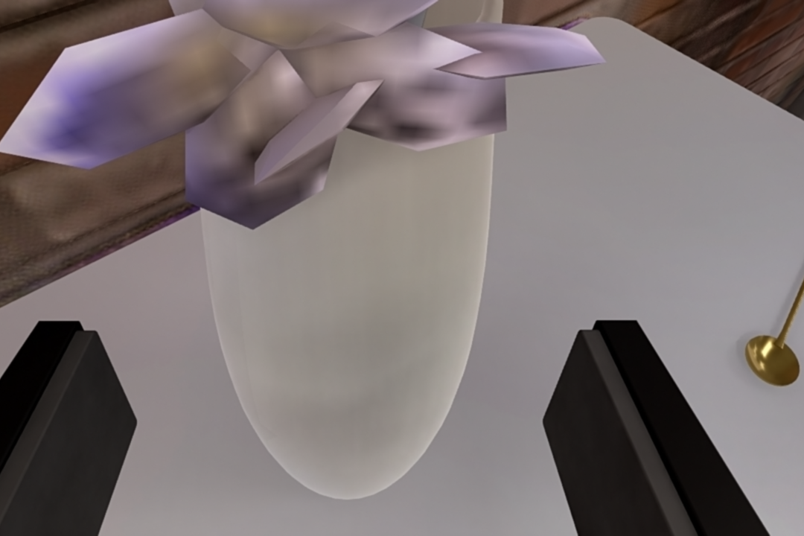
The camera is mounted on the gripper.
Quick one: fingertip distance to the gold long-handled spoon at <774, 366>? -> Approx. 28.4 cm.
How far sideways must you move the gripper to be aligned with the tall white vase at <344, 318>? -> 0.1 cm to the right.
Closer to the TCP: the spot at pixel <432, 173> or the spot at pixel <430, 432>? -> The spot at pixel <432, 173>.
Need the left-right offset of the spot at pixel <448, 155> wrt the fingertips. -> 1.6 cm to the right.
how far do the fingers have to go forward to get to the tall white vase at <344, 318> -> Approx. 0.8 cm.
How far forward is the spot at pixel <448, 155>, measured from the fingertips along where the gripper points? -> Approx. 1.0 cm.
